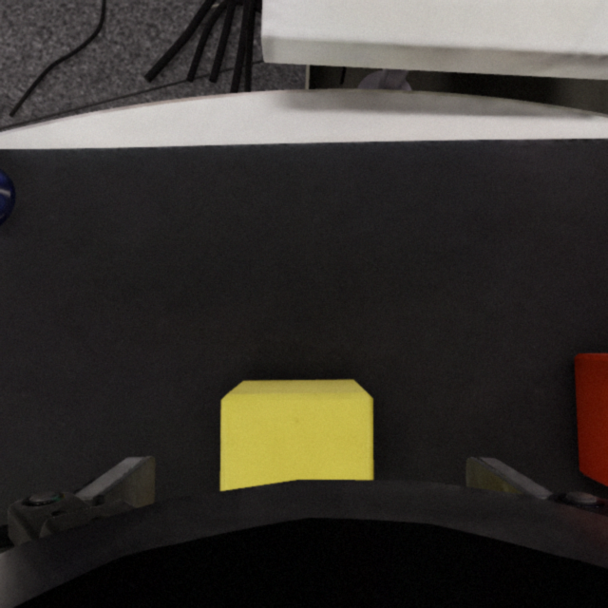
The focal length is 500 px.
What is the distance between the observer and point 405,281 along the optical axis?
21.5 centimetres

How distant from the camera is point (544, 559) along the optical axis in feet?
0.083

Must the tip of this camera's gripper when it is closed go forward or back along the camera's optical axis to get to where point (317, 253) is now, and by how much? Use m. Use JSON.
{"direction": "forward", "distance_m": 0.066}

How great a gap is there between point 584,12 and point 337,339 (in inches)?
6.36

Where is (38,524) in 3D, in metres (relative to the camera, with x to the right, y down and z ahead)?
(-0.043, 0.036, 0.081)

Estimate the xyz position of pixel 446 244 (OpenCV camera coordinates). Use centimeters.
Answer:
(6.2, -2.6, 21.6)

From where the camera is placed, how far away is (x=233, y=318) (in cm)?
21.4

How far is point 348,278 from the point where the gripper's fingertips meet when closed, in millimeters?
92

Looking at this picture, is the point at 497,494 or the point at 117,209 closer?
the point at 497,494

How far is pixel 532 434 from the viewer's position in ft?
0.695

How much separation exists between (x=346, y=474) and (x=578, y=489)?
4.55 inches

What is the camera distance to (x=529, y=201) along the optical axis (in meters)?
0.217

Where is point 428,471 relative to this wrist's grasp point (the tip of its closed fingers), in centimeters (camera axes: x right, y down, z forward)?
(5.1, 1.8, 6.1)

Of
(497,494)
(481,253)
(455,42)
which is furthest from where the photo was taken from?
(481,253)

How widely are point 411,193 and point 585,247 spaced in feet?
0.257

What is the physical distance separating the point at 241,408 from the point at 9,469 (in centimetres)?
11.9

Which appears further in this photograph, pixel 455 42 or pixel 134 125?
pixel 134 125

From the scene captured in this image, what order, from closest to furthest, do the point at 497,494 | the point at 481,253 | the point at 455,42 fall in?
the point at 497,494 → the point at 455,42 → the point at 481,253

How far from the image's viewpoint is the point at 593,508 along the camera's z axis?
89mm

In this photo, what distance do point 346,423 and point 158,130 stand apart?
150 millimetres

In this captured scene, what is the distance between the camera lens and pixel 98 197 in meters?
0.216

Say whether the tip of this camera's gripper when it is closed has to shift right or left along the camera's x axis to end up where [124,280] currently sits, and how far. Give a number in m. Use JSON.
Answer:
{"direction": "left", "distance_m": 0.078}

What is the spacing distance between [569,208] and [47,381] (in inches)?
9.25

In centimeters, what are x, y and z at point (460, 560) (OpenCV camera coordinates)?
(0.8, 1.3, 2.6)

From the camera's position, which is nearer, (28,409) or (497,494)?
(497,494)

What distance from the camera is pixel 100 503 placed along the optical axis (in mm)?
101

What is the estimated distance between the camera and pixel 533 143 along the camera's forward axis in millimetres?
219
